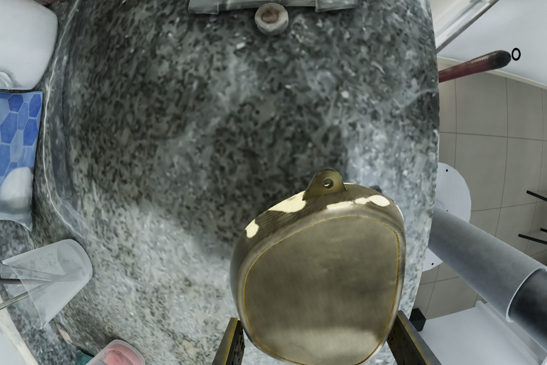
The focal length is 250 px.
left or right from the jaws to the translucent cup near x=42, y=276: left
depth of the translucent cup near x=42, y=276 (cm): 12
